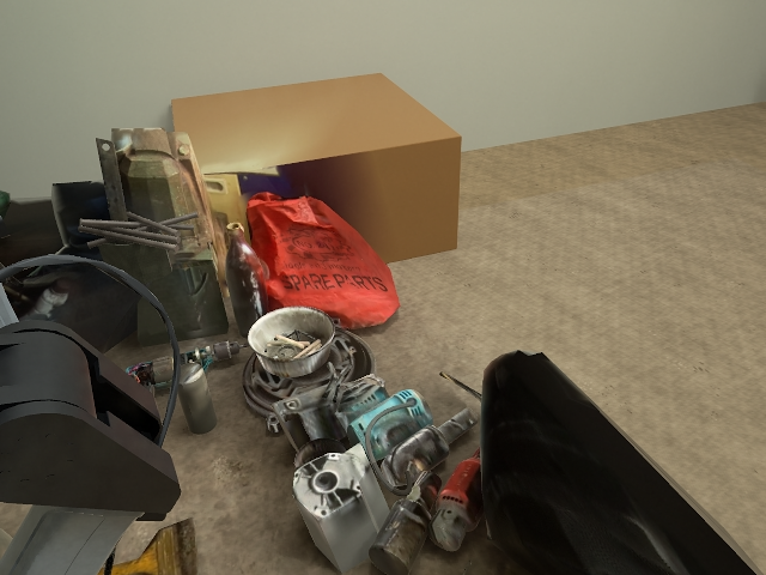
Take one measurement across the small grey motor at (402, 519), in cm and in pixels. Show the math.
Physical size ≈ 6.0 cm
Endpoints: (389, 513), (428, 532)
Size in the image = sqrt((428 - 389)^2 + (532 - 513)^2) = 43 px
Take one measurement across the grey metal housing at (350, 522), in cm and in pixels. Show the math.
Physical size ≈ 15.5 cm
Endpoints: (321, 456), (366, 559)
Size in the image = sqrt((366 - 321)^2 + (559 - 456)^2) = 112 px
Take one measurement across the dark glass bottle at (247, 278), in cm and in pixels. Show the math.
Physical size ≈ 7.7 cm
Endpoints: (226, 283), (264, 275)
Size in the image = sqrt((264 - 226)^2 + (283 - 275)^2) = 39 px
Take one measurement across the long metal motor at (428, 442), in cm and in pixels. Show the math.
Physical size ≈ 6.0 cm
Endpoints: (420, 430), (441, 462)
Size in the image = sqrt((441 - 420)^2 + (462 - 430)^2) = 38 px
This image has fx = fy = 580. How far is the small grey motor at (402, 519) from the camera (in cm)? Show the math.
Distance from the camera = focal length * physical size / size in the image = 580 * 6.0 / 43 = 80.9 cm
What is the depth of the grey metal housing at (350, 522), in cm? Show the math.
Distance from the camera = focal length * physical size / size in the image = 580 * 15.5 / 112 = 80.3 cm
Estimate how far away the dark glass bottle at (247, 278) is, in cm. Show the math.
Distance from the camera = focal length * physical size / size in the image = 580 * 7.7 / 39 = 114.5 cm
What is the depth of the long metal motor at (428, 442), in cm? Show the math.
Distance from the camera = focal length * physical size / size in the image = 580 * 6.0 / 38 = 91.6 cm
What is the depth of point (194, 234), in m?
1.12
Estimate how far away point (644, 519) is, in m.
0.68
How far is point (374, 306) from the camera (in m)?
1.24
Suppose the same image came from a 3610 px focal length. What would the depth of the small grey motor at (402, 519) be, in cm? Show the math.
Distance from the camera = focal length * physical size / size in the image = 3610 * 6.0 / 43 = 503.7 cm
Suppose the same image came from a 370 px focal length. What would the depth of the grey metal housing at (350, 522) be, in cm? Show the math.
Distance from the camera = focal length * physical size / size in the image = 370 * 15.5 / 112 = 51.2 cm
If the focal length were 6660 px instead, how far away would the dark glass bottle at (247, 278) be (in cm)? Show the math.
Distance from the camera = focal length * physical size / size in the image = 6660 * 7.7 / 39 = 1314.9 cm
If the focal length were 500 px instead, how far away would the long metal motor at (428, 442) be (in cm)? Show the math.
Distance from the camera = focal length * physical size / size in the image = 500 * 6.0 / 38 = 78.9 cm
